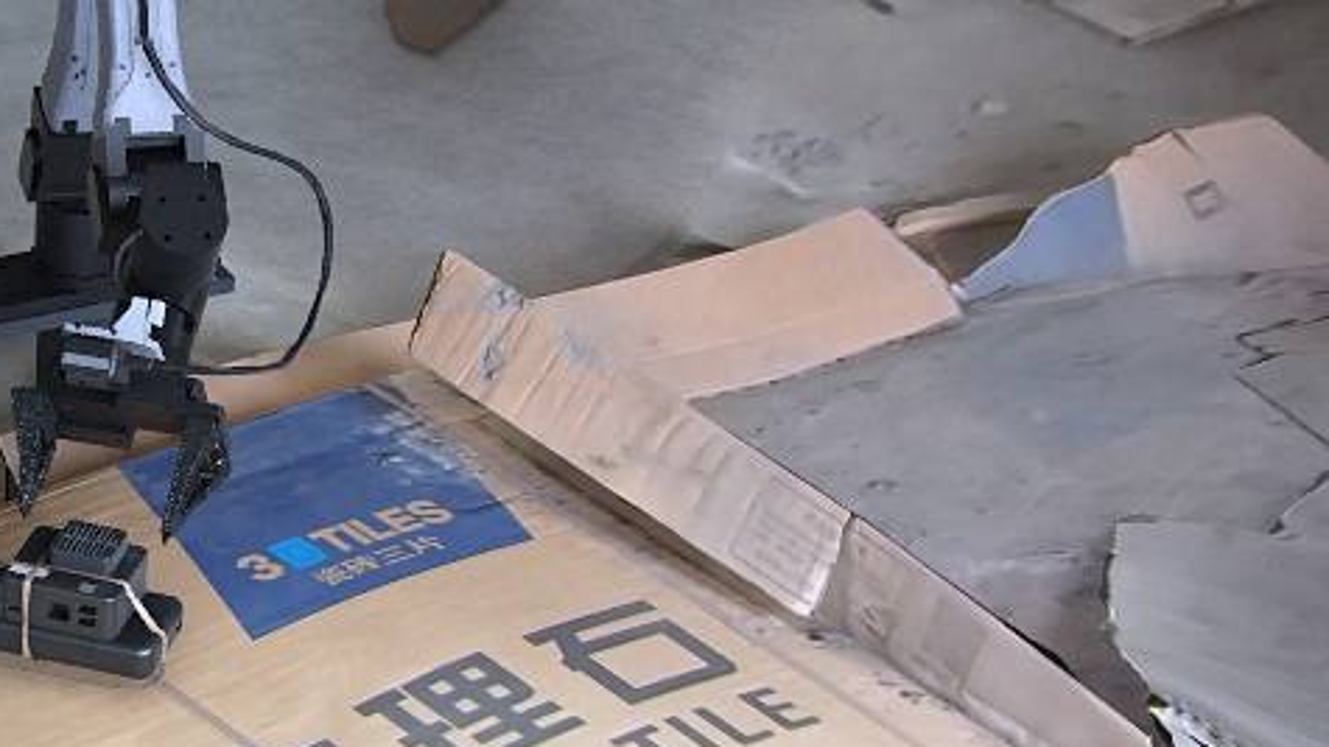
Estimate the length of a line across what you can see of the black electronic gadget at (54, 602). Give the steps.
Real size ≈ 9.1 cm
Endpoints: (44, 659), (69, 521)
Size in pixels = √((69 − 44)² + (659 − 521)²) = 140 px
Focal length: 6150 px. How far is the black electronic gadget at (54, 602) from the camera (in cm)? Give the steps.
Depth = focal length × real size / size in pixels = 6150 × 9.1 / 140 = 399.8 cm
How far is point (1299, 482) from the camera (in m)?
4.439
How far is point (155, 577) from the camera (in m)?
4.021
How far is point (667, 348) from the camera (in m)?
4.499
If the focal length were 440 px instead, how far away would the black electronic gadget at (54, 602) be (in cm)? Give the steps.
Depth = focal length × real size / size in pixels = 440 × 9.1 / 140 = 28.6 cm
